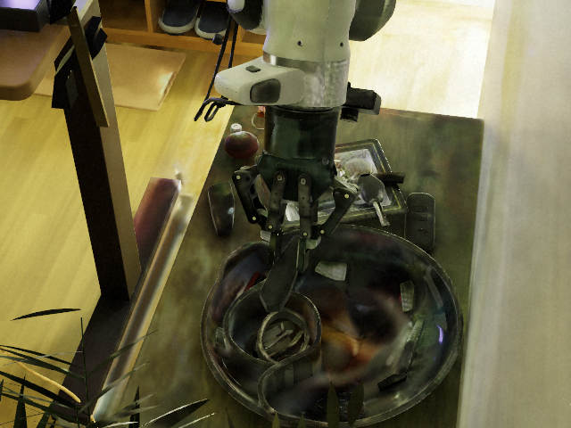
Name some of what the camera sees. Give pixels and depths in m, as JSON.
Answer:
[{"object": "small dark elongated block", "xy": [393, 381], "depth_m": 1.036}, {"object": "shoe", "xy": [171, 22], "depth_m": 2.737}, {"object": "empty tape roll", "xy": [303, 323], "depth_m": 1.078}, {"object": "white green flat chip", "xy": [334, 273], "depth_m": 1.151}, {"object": "potted plant", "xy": [19, 421], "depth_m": 0.549}]

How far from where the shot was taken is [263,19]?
0.992 meters

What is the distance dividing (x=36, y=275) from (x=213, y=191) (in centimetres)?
105.8

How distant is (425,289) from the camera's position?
1115mm

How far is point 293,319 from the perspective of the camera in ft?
3.575

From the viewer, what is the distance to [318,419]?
1.003 meters

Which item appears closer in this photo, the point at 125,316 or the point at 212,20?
the point at 125,316

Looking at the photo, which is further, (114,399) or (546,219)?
(114,399)

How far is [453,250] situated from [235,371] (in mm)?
317

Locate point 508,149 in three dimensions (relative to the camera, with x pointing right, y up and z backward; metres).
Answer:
(0.174, 0.051, -0.782)

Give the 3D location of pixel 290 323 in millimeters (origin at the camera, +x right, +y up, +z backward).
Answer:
(5, -120, -1096)

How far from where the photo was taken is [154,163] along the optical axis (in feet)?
8.055

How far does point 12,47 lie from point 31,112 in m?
1.278

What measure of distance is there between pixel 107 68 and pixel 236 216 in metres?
0.600

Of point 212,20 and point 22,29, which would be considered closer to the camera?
point 22,29

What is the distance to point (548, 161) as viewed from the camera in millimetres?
475

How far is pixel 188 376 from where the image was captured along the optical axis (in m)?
1.067

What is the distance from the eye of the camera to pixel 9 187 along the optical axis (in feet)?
7.865
